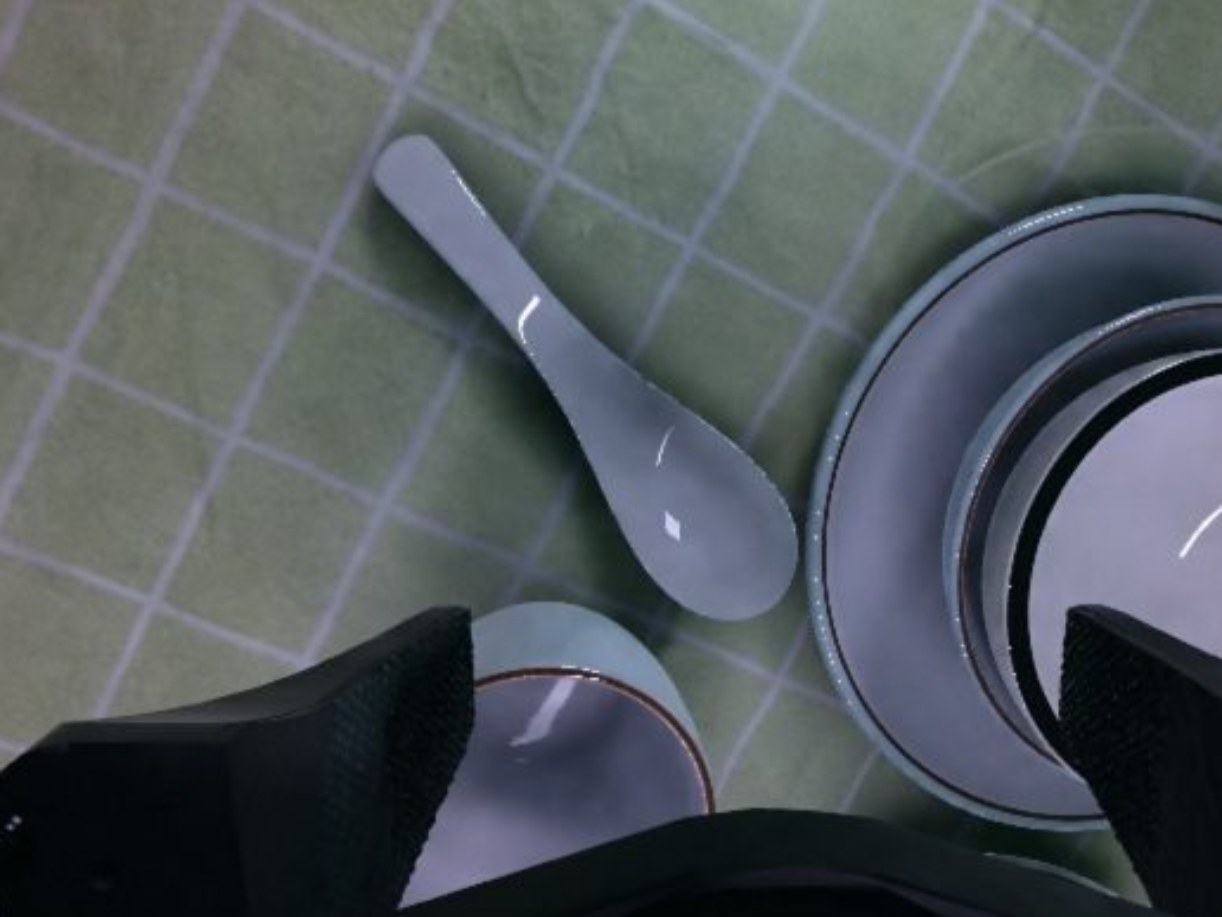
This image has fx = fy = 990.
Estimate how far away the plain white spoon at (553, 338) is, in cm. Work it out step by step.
Physical size: about 14.2 cm
Endpoints: (391, 144), (774, 604)
Apparent size = sqrt((774 - 391)^2 + (604 - 144)^2) = 599 px
Depth = focal length * physical size / apparent size = 990 * 14.2 / 599 = 23.5 cm
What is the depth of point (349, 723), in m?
0.119
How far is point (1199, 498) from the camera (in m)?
0.270
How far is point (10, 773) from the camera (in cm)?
9.1
